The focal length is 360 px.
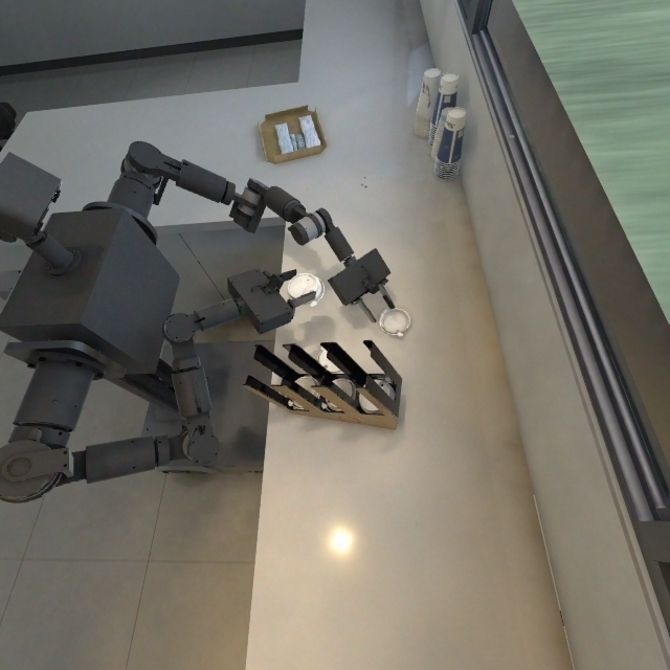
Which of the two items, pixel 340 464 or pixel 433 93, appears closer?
pixel 340 464

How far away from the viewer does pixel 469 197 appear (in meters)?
1.24

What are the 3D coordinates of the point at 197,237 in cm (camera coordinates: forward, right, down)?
(146.6, -56.7, -40.3)

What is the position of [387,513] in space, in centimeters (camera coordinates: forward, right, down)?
(84.5, 12.6, 42.4)

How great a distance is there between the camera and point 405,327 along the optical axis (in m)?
1.07

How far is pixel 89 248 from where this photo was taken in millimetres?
720

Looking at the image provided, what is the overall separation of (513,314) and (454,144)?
67.4 cm

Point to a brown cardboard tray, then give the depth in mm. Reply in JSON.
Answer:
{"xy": [276, 155], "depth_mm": 1455}

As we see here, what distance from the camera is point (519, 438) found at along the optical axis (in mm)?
892

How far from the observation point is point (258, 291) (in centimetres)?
82.1

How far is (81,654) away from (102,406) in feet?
3.44

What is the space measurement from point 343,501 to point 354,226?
0.89 m

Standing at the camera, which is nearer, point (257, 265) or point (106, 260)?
point (106, 260)

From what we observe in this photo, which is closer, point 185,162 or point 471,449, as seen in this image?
point 471,449

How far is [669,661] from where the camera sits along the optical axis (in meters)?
0.47

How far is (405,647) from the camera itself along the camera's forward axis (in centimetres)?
73.0

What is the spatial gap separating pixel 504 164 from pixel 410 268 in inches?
14.94

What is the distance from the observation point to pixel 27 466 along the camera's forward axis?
1.842 ft
